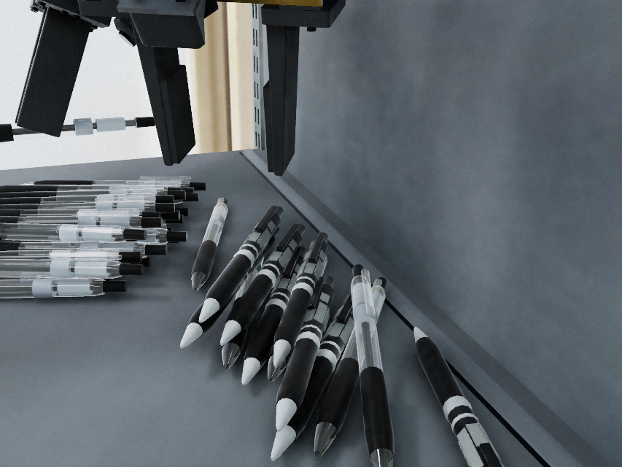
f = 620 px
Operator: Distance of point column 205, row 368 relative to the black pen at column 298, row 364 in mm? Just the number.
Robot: 54
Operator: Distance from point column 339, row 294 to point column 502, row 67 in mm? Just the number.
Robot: 155
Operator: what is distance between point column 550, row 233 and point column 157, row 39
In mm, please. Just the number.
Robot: 169
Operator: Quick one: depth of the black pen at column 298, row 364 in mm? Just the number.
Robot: 262
